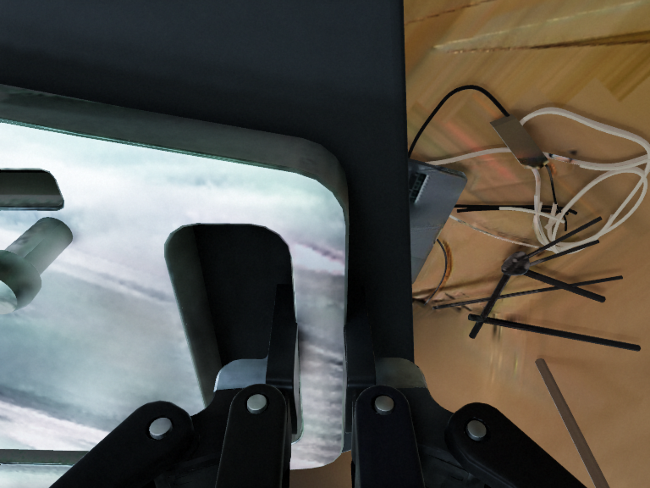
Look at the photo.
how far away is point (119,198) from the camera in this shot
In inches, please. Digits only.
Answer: 3.8
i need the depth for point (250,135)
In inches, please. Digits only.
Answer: 4.0
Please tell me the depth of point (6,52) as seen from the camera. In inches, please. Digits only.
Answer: 3.9
